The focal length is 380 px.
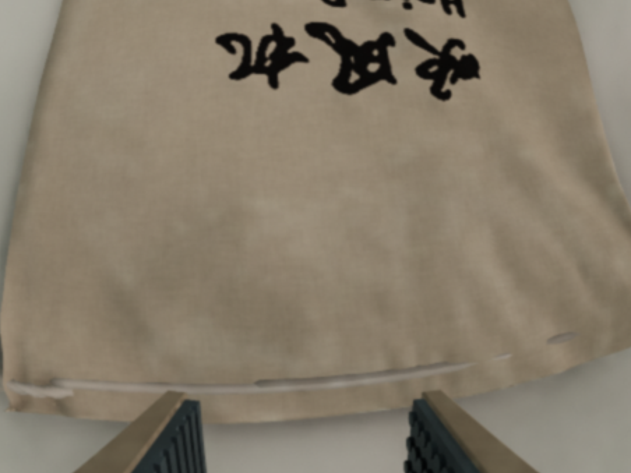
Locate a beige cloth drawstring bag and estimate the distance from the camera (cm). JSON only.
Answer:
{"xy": [342, 223], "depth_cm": 12.4}

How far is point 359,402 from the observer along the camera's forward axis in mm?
114

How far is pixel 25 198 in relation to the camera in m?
0.108

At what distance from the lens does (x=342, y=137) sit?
0.428ft

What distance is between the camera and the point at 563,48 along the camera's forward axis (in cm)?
14.6

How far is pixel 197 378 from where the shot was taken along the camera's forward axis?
0.361 feet

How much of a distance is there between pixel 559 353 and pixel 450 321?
0.045 m

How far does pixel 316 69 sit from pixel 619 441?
24.0 cm

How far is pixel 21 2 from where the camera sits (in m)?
0.122

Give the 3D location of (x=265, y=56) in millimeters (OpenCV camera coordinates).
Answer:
(-18, -66, 129)

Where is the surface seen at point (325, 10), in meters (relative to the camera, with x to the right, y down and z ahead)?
(0.005, -0.089, 0.133)

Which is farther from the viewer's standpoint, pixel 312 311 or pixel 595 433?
pixel 595 433

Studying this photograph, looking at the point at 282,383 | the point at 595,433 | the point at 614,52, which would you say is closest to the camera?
the point at 282,383

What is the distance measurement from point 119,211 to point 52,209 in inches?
1.03

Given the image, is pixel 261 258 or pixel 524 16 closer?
pixel 261 258

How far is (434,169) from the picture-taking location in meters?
0.132

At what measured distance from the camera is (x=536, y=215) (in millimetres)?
127

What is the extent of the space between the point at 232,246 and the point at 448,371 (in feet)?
0.260
